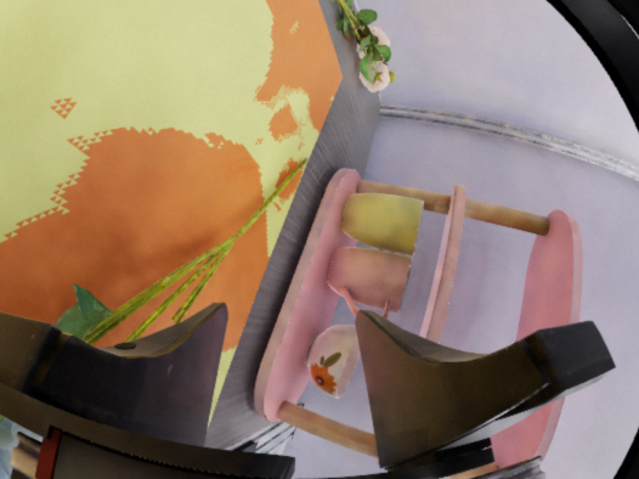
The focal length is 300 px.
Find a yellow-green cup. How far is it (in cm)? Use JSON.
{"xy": [403, 217], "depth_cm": 36.9}
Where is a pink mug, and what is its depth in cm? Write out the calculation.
Pixel: (366, 276)
Endpoints: (363, 304), (372, 249)
Size in the image = sqrt((372 - 363)^2 + (304 - 249)^2) = 56 px
True size ≈ 7.7 cm
Distance = focal length * true size / size in the image = 300 * 7.7 / 56 = 41.2 cm
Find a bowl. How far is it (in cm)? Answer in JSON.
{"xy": [335, 371], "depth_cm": 36.5}
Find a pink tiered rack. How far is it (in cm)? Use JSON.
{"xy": [563, 272], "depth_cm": 26.2}
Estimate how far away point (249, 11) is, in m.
0.188
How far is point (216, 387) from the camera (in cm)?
27.2
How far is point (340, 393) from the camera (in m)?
0.418
